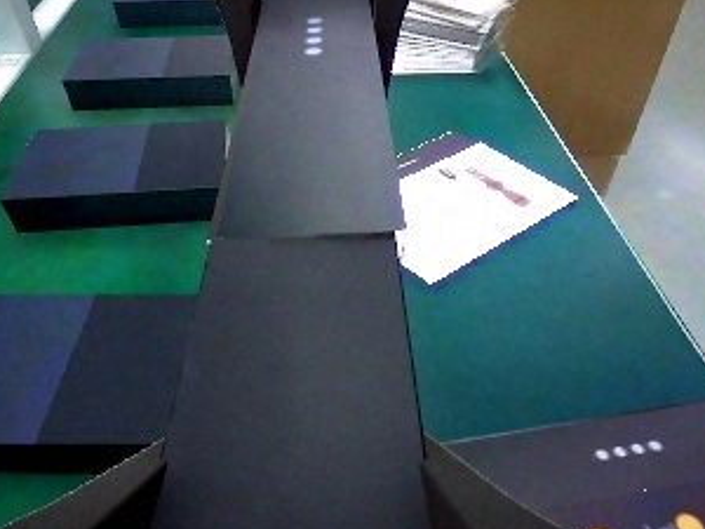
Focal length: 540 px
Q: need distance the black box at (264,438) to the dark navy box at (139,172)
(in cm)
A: 41.7 cm
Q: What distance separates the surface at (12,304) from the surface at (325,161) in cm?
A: 30.2 cm
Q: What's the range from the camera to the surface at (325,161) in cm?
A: 11.1 cm
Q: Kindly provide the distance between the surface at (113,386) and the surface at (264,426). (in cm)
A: 25.2 cm
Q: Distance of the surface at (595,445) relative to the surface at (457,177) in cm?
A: 31.1 cm
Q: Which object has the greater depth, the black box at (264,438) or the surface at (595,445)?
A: the surface at (595,445)
